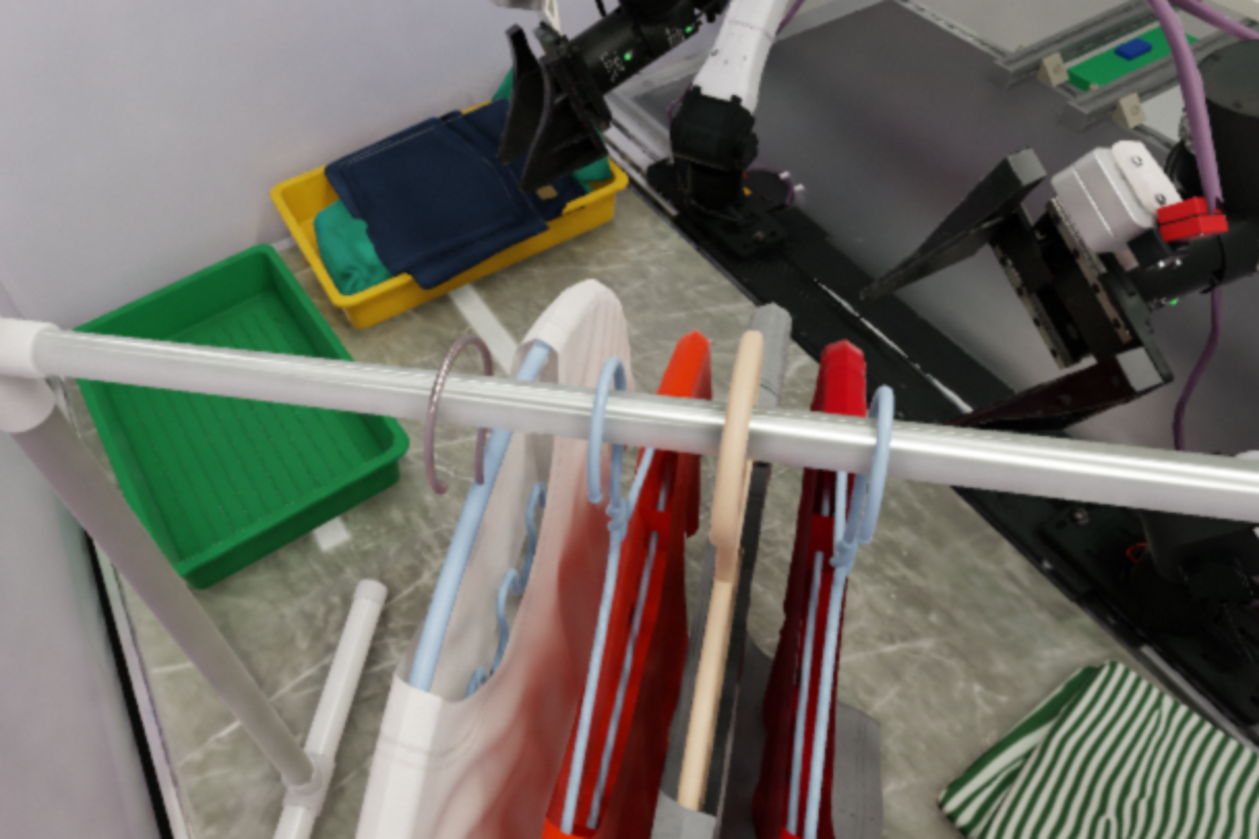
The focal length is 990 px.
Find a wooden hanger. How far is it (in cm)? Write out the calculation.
Location: (699, 726)
Edge pixels: (687, 807), (756, 330)
Span in pixels = sqrt((756 - 687)**2 + (807 - 330)**2) = 482 px
Actual span ~ 16.0 cm
Distance = focal length * actual span / span in pixels = 990 * 16.0 / 482 = 32.9 cm
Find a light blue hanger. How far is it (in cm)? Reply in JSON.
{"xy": [466, 538], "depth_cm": 36.4}
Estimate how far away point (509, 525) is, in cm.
47.0
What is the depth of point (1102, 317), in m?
0.500
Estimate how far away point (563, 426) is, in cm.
31.1
